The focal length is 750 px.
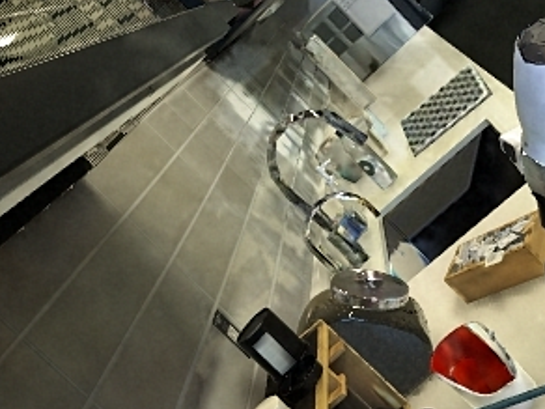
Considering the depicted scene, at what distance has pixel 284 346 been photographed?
3.544 feet

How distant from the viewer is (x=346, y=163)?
2461 millimetres

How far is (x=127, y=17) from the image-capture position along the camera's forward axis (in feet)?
3.630

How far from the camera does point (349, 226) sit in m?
2.000

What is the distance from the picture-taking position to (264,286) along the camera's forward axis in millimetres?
1450

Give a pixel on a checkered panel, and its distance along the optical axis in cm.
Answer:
(428, 120), 222.9 cm

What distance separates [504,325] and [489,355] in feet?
0.484

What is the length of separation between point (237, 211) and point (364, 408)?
24.49 inches

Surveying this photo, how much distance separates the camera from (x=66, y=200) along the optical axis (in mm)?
1102

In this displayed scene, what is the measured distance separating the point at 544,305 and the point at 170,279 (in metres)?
0.561

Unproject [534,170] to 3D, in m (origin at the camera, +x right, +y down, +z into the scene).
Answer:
(0.279, -0.036, 0.793)

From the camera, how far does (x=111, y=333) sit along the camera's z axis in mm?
963

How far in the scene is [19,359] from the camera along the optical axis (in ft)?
2.642

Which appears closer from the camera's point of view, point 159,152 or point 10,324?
point 10,324

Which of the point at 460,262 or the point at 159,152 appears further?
the point at 159,152

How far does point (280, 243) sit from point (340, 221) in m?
0.345

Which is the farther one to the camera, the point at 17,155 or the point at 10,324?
the point at 10,324

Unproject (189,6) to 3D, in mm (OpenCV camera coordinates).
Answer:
(-121, -287, 1069)
